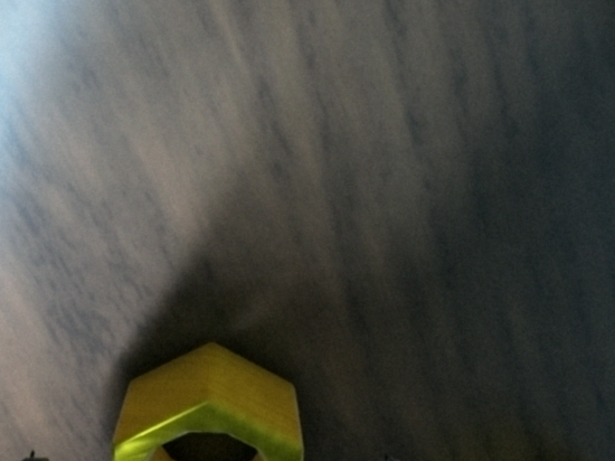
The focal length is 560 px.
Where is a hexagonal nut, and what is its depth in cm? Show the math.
Position in the image: (261, 397)
Edge pixels: (119, 415), (298, 415)
Span in the image = 298 - 119 = 179 px
Actual span ~ 2.9 cm
Depth = focal length * actual span / span in the image = 560 * 2.9 / 179 = 9.1 cm
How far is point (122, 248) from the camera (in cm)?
9.5
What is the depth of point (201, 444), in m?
0.10
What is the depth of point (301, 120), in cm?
8.8
